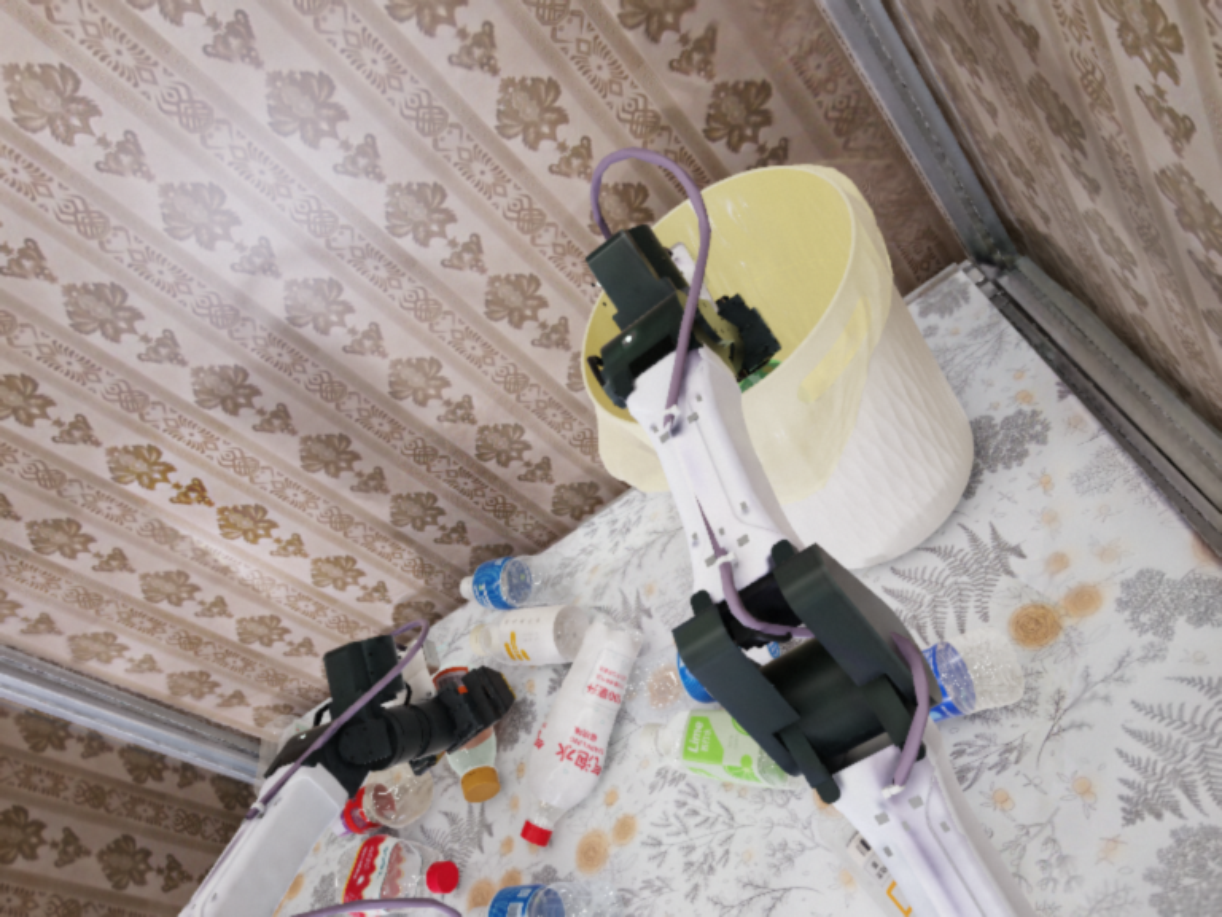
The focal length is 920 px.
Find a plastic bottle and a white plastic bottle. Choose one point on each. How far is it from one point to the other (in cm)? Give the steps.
Plastic bottle: pixel (486, 757), depth ≈ 101.7 cm
White plastic bottle: pixel (579, 742), depth ≈ 93.1 cm
Difference across the image ≈ 11.4 cm
Depth difference = 101.7 - 93.1 = 8.6 cm
Distance = sqrt(difference across the image^2 + depth difference^2) = sqrt(11.4^2 + 8.6^2) = 14.3 cm
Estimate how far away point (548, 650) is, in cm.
101.1
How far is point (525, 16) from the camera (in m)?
0.78
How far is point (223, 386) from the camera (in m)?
0.95
